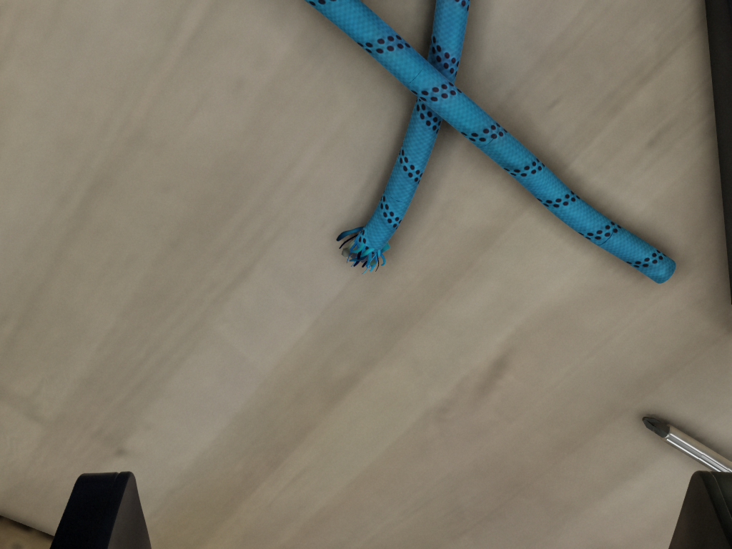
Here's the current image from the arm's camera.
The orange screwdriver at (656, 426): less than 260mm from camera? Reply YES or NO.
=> NO
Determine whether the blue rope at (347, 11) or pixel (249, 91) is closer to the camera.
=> The blue rope at (347, 11)
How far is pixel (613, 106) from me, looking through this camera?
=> Approximately 344mm
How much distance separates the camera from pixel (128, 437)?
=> Approximately 494mm
